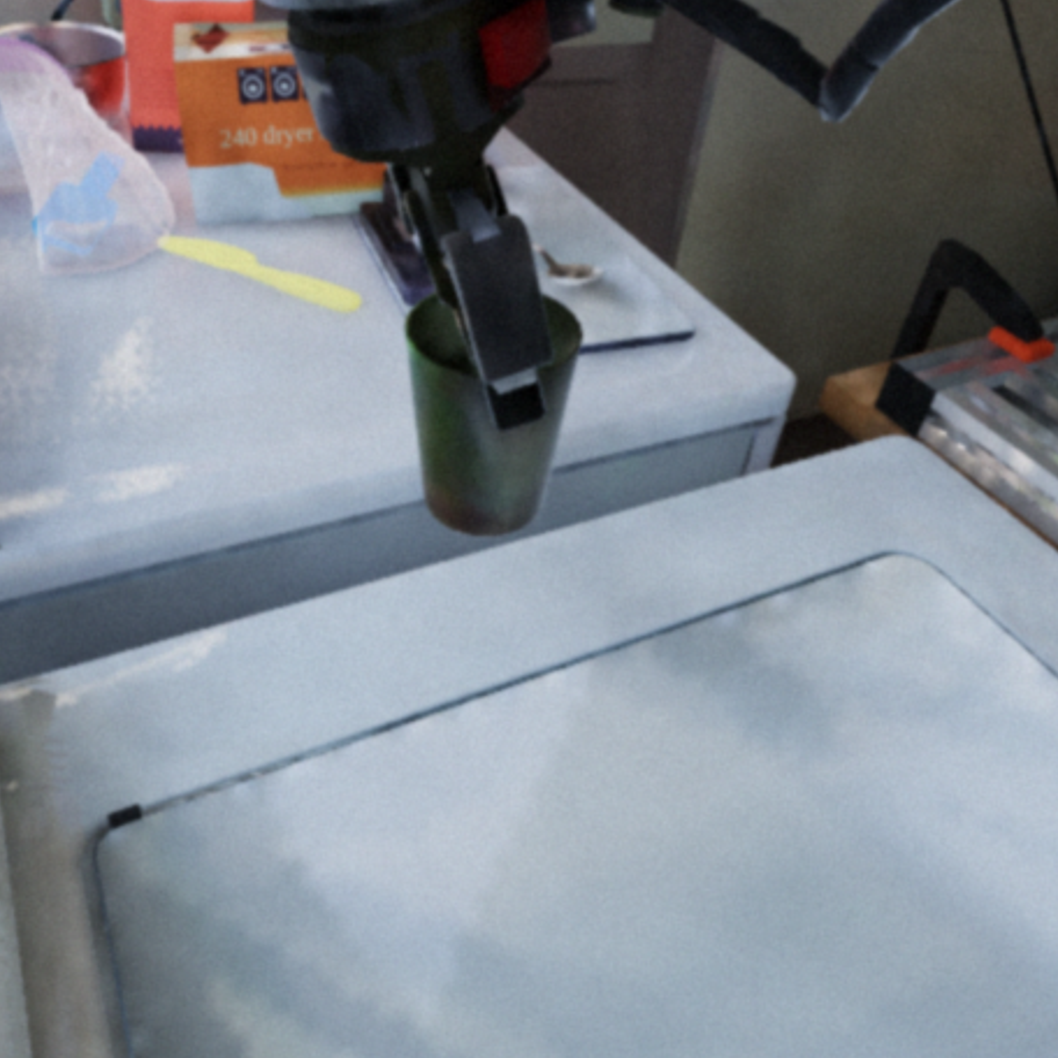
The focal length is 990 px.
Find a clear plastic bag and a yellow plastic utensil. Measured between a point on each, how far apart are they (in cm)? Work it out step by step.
Clear plastic bag: pixel (121, 196), depth ≈ 69.3 cm
Yellow plastic utensil: pixel (300, 284), depth ≈ 70.8 cm
Difference across the image ≈ 13.6 cm
Depth difference = 70.8 − 69.3 = 1.5 cm
Straight-line distance = √(difference across the image² + depth difference²) = √(13.6² + 1.5²) = 13.7 cm
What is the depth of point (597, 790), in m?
0.409
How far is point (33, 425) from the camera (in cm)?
56.4
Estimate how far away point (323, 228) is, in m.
0.793
